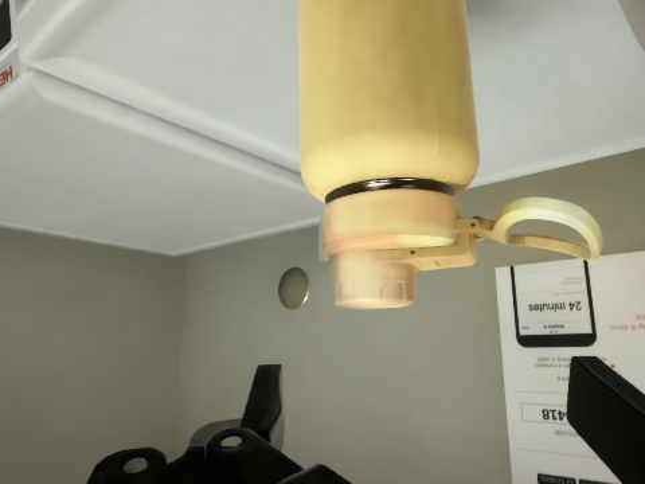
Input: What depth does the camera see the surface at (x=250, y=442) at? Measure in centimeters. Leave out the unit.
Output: 10.7
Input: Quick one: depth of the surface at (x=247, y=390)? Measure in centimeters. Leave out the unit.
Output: 131.8
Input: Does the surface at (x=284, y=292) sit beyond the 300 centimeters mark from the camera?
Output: no
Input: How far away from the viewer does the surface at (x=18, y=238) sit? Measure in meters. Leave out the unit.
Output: 1.240
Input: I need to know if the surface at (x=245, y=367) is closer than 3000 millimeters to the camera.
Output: yes
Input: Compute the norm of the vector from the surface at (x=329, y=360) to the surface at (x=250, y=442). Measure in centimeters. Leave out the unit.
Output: 108.3
